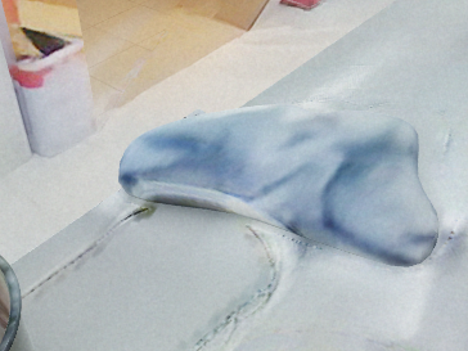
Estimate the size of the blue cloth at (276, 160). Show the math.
Real size ≈ 21.7 cm
Edge pixels: (155, 128), (430, 201)
Size in the image = sqrt((430 - 155)^2 + (201 - 128)^2) = 285 px
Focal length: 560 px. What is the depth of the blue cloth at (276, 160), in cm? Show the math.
Depth = focal length * real size / size in the image = 560 * 21.7 / 285 = 42.6 cm
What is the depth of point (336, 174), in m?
0.414
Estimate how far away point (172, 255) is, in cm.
41.2
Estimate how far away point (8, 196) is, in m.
1.764
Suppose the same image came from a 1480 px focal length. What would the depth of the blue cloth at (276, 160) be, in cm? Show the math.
Depth = focal length * real size / size in the image = 1480 * 21.7 / 285 = 112.7 cm
